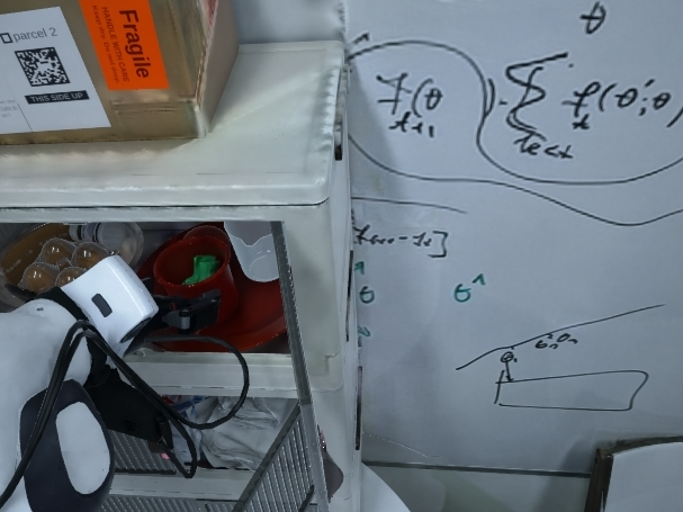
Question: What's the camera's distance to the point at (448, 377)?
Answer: 112.4cm.

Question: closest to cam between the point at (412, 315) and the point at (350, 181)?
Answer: The point at (350, 181).

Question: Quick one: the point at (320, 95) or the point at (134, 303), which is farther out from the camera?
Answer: The point at (320, 95).

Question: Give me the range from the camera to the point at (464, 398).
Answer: 116.5cm.

